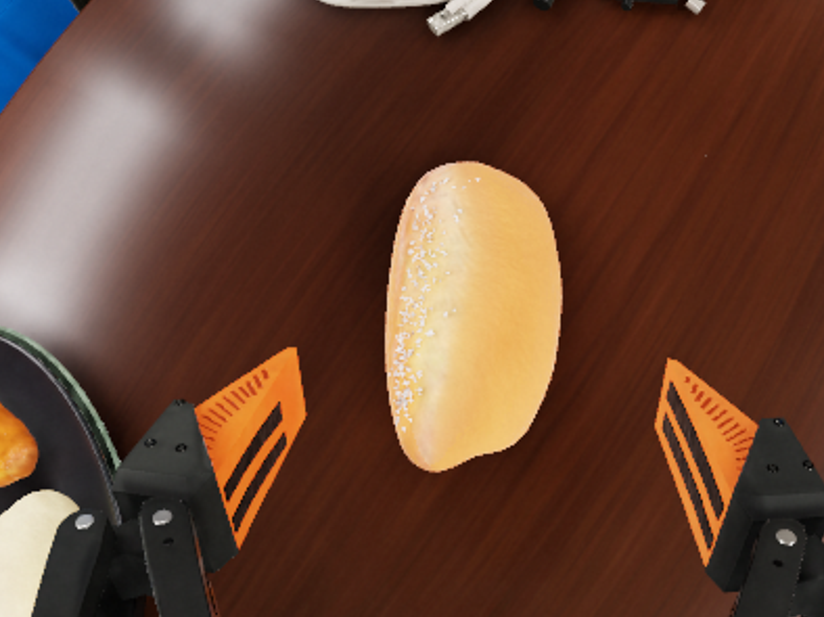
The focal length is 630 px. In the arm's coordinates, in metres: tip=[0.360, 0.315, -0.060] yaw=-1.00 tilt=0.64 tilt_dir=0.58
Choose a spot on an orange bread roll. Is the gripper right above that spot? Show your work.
Orange bread roll: at (475, 358)
Spot straight below the gripper: (481, 382)
Offset right in the image: about -0.003 m
Offset up in the image: about 0.009 m
Image right, in the arm's axes = (cos(yaw), sin(yaw)) = (cos(-1.00), sin(-1.00)) = (0.540, -0.841)
Image up, in the arm's axes = (-sin(yaw), cos(yaw)) = (0.841, 0.540)
Move = offset right * image right + offset up * image up = -0.003 * (0.540, -0.841) + 0.009 * (0.841, 0.540) = (0.006, 0.007) m
Goal = tip + move = (0.360, 0.315) + (0.006, 0.007) = (0.366, 0.322) m
Length of the move = sqrt(0.006^2 + 0.007^2) = 0.009 m
Lined up (within 0.02 m)? 0.009 < 0.02, so yes
